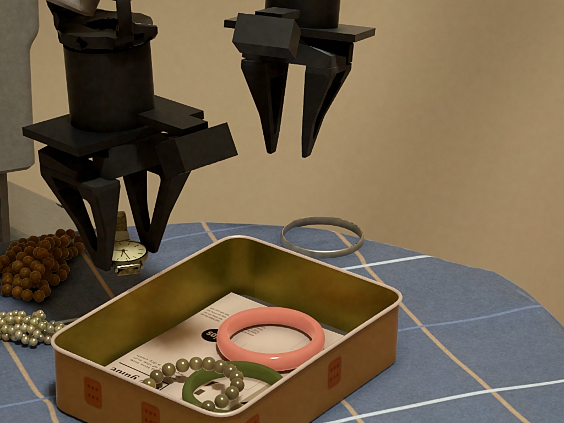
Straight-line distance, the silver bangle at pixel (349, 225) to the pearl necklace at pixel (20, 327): 1 foot.
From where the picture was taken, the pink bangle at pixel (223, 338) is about 4 feet away.
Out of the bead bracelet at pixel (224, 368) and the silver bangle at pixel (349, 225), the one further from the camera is the silver bangle.
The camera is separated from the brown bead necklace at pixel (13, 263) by 5 feet.
